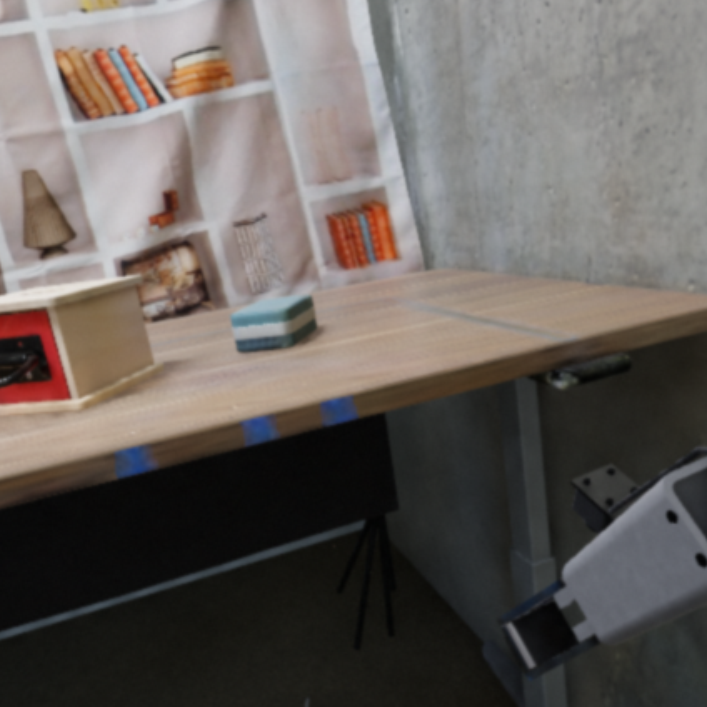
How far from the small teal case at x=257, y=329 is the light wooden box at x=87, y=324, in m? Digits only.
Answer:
0.19
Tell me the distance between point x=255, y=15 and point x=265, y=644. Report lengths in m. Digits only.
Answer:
1.39
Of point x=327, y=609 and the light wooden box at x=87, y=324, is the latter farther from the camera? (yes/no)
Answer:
no
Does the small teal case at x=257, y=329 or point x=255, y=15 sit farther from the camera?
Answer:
point x=255, y=15
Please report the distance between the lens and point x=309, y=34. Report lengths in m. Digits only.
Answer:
1.34
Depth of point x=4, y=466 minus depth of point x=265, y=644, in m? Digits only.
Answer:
-1.18
